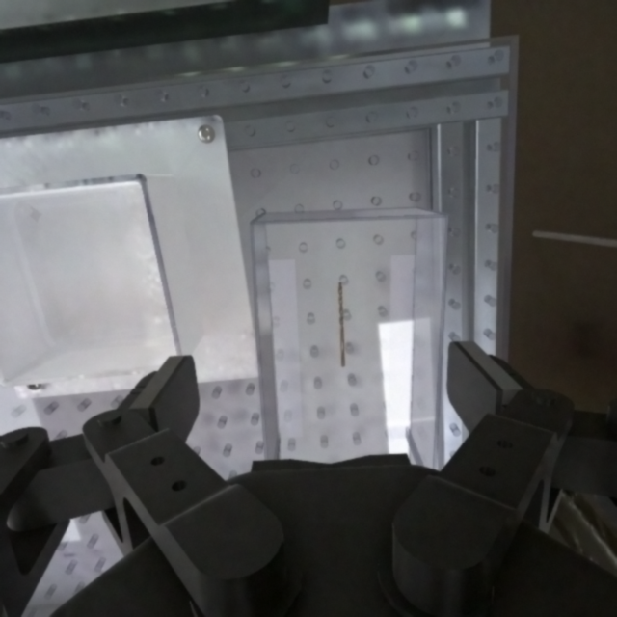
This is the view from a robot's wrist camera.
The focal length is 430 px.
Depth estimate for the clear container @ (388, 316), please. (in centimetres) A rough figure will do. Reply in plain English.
Its depth is about 29 cm.
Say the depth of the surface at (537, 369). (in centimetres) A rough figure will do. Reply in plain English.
Close to 114 cm.
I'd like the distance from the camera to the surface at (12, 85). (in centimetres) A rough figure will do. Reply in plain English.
It's 30 cm away.
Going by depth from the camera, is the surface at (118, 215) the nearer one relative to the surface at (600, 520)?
yes
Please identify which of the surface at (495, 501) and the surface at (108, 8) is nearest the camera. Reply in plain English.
Closer: the surface at (495, 501)
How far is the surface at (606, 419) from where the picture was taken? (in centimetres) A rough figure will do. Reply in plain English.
I'd say 10 cm.
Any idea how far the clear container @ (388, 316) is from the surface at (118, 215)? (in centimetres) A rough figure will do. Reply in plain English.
About 19 cm.
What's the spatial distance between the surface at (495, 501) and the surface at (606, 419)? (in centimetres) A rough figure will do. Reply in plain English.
Around 5 cm.
